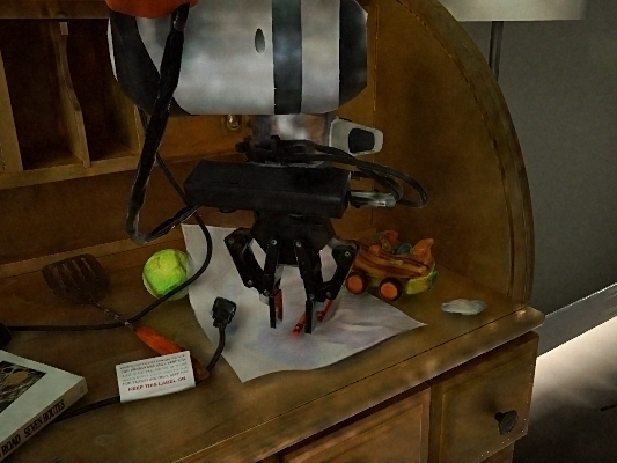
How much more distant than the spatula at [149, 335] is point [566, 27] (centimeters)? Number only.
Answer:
85.0
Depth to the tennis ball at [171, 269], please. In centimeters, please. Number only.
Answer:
65.2
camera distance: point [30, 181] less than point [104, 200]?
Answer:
yes
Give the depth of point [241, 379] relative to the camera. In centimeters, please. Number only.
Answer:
50.5
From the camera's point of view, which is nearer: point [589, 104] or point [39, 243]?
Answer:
point [39, 243]
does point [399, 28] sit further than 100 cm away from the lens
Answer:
no
